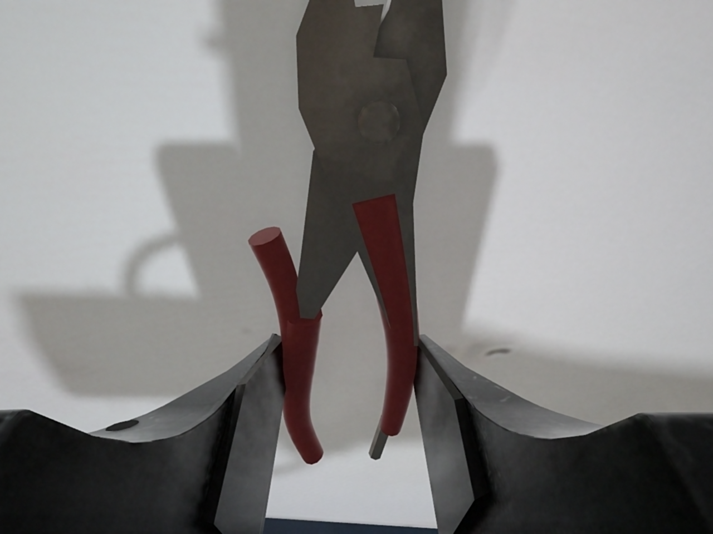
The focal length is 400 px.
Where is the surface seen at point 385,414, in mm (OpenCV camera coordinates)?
(11, 58, 155)

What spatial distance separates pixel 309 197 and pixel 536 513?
8.1 cm

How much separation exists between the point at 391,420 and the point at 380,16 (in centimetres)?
13.4

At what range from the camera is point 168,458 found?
0.061 meters

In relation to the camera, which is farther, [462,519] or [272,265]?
[272,265]

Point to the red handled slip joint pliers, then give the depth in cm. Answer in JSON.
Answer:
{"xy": [400, 70], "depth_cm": 8.5}

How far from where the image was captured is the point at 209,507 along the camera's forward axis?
0.076 m

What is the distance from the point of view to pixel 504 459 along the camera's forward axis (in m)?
0.067

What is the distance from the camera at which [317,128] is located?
0.092m

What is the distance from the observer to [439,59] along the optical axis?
0.086 m

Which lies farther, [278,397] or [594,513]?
[278,397]

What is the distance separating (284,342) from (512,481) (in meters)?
0.084

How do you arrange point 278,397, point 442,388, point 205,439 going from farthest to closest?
point 278,397, point 442,388, point 205,439

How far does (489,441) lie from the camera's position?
0.074 meters

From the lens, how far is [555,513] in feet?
0.168

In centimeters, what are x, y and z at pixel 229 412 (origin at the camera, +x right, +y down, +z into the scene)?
(-2.9, 3.3, 8.9)

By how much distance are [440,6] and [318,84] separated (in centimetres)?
2.9

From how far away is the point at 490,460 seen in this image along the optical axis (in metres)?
0.074
